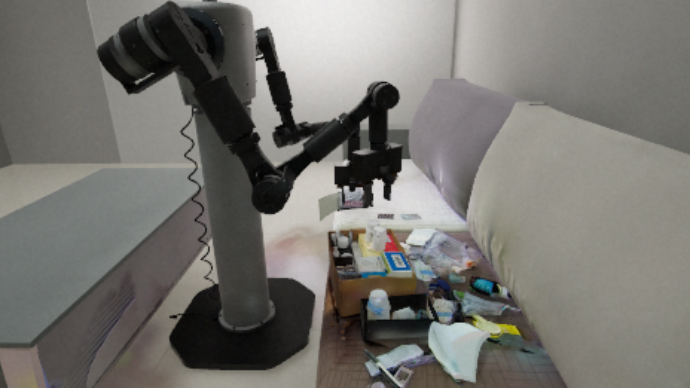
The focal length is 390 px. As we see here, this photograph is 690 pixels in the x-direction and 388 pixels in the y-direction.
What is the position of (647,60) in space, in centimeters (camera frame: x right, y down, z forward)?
(83.0, -36.9, 108.4)

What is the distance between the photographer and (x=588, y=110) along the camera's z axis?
1366mm

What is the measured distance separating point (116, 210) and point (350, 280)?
0.981 metres

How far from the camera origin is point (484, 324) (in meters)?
0.942

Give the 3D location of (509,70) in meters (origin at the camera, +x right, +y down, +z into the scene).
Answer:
(0.857, -0.650, 2.056)

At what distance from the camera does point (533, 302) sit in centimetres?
84.8

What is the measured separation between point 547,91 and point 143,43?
1.536 metres

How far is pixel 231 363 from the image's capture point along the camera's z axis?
51.21 inches

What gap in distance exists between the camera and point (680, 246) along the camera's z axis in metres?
0.555

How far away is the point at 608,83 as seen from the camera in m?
1.250

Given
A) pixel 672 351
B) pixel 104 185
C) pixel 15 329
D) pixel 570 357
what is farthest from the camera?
pixel 104 185

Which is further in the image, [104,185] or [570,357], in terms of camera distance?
[104,185]

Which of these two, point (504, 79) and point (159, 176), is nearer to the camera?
point (159, 176)

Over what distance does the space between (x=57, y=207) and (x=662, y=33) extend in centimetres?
201.7

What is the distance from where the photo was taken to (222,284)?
1405mm

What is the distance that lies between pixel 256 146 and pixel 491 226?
66.2cm

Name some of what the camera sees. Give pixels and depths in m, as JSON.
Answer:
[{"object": "white flared container", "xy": [455, 347], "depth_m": 0.851}, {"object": "clear plastic bag", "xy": [445, 256], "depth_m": 1.182}, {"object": "cardboard medicine box", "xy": [362, 286], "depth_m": 0.965}]

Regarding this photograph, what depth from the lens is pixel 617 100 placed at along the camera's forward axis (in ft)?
3.970
